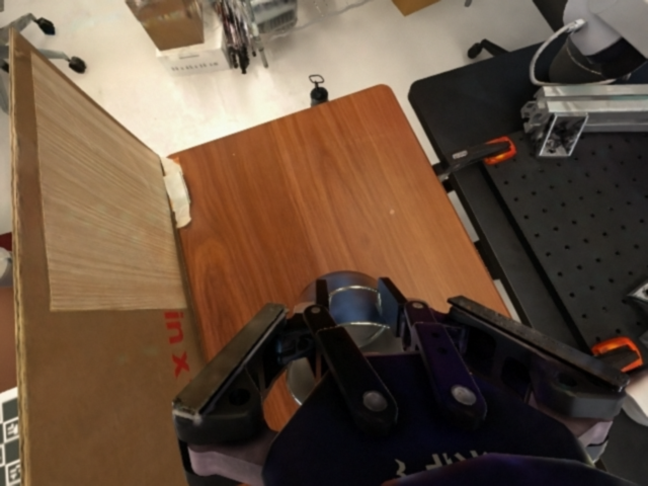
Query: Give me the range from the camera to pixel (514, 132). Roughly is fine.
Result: It's roughly 36 cm from the lens.
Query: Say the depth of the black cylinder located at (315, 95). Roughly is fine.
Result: The depth is 99 cm.
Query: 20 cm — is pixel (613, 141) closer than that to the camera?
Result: no
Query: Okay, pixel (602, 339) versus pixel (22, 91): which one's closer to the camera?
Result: That would be pixel (22, 91).
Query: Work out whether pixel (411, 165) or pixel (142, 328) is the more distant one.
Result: Pixel (411, 165) is further away.
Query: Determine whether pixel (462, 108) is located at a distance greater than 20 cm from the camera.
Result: yes
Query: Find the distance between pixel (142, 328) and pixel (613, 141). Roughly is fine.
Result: Approximately 60 cm.
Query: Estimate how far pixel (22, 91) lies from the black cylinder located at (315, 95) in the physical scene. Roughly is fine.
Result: Estimated: 95 cm.
